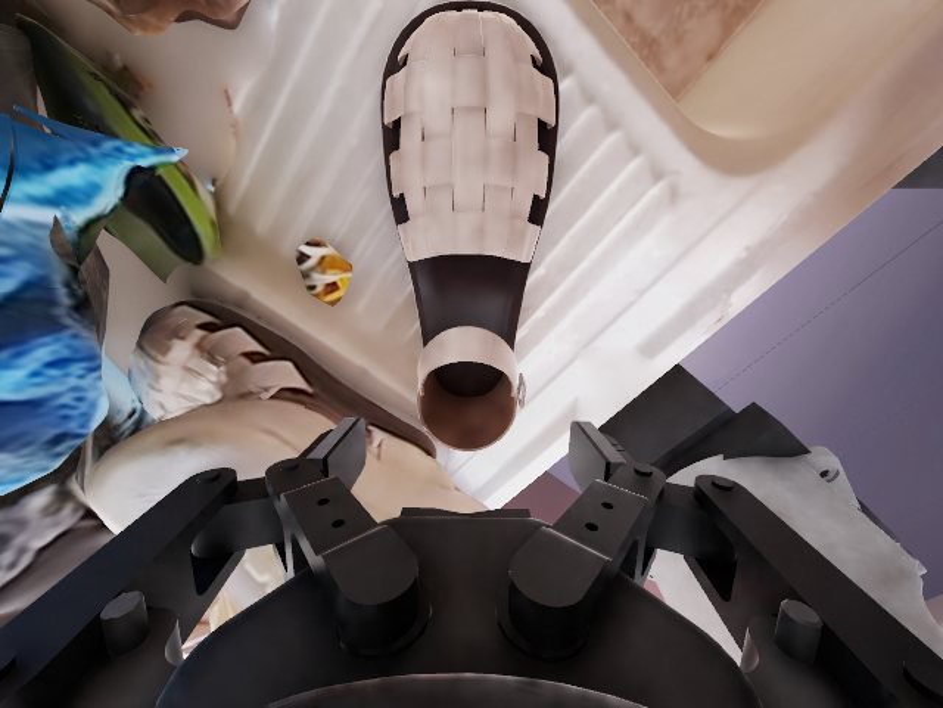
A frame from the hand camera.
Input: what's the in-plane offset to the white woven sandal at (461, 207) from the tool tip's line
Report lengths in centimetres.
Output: 0.3 centimetres to the left / 10.1 centimetres up
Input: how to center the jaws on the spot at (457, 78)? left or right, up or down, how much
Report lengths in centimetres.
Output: 0.5 centimetres to the left / 15.4 centimetres up
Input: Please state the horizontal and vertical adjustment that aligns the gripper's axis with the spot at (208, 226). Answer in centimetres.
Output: 16.4 centimetres to the left / 10.1 centimetres up
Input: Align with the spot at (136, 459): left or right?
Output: left
